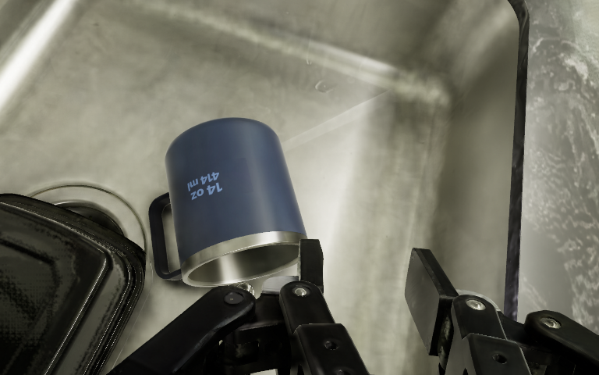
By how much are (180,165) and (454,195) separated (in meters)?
0.206

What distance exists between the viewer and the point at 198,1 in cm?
42.8

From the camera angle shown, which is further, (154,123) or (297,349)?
(154,123)

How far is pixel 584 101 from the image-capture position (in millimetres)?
282

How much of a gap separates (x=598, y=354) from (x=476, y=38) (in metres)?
0.322

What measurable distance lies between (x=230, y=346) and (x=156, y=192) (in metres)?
0.267

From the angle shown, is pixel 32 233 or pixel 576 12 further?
pixel 576 12

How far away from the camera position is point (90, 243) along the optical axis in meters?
0.289

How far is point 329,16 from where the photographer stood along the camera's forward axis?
0.407 m

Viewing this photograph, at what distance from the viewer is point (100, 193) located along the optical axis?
0.356 m

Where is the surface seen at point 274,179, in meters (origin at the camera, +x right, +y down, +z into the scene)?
(-0.017, -0.006, 0.292)

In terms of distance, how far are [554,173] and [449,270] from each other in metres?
0.094

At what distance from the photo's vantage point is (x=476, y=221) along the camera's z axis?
29.1cm

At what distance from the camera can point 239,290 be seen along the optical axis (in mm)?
121

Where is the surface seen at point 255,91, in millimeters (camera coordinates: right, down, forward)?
(-42, -91, 412)

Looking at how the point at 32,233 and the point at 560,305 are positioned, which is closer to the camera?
the point at 560,305

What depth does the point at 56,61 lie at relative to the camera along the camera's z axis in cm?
39.2
